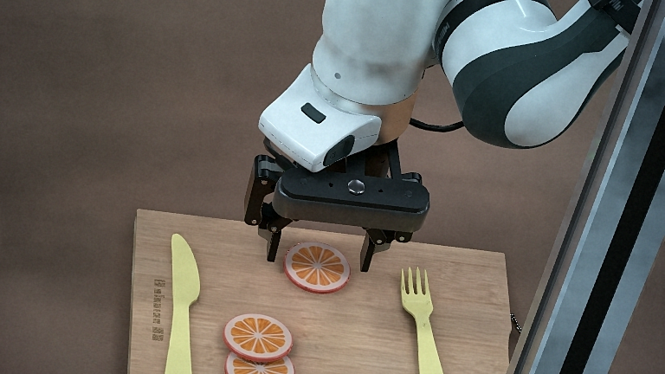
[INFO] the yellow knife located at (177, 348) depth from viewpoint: 2.10 m
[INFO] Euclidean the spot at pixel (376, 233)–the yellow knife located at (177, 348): 0.19 m
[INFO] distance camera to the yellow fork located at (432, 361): 2.14 m
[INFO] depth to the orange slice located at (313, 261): 2.20 m
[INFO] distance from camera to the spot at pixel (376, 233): 2.15 m
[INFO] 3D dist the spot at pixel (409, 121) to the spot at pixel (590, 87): 0.17 m
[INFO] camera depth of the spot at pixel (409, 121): 2.05 m
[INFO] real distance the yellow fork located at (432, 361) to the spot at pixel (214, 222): 0.23 m
